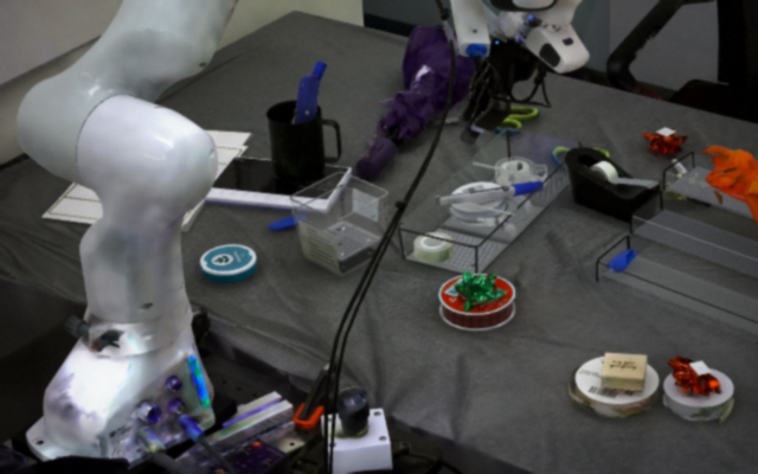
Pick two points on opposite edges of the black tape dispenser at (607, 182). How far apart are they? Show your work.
Physical size ≈ 7.5 cm
Opposite edges: (594, 210), (616, 163)
Size in pixels = √((616 - 594)² + (210 - 163)²) = 52 px
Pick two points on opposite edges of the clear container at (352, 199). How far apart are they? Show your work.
Physical size ≈ 10.7 cm
Opposite edges: (305, 219), (374, 184)
Size in pixels = √((374 - 305)² + (219 - 184)²) = 77 px
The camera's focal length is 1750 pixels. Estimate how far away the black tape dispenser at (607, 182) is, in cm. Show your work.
Depth = focal length · physical size / size in pixels = 1750 · 7.5 / 52 = 252.4 cm
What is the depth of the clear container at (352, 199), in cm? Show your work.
Depth = focal length · physical size / size in pixels = 1750 · 10.7 / 77 = 243.2 cm
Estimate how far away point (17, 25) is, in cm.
268.3
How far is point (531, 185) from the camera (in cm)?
247.6
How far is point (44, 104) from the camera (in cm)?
186.3
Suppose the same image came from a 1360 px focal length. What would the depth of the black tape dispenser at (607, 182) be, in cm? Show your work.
Depth = focal length · physical size / size in pixels = 1360 · 7.5 / 52 = 196.2 cm
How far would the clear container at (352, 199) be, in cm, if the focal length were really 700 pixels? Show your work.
Depth = focal length · physical size / size in pixels = 700 · 10.7 / 77 = 97.3 cm
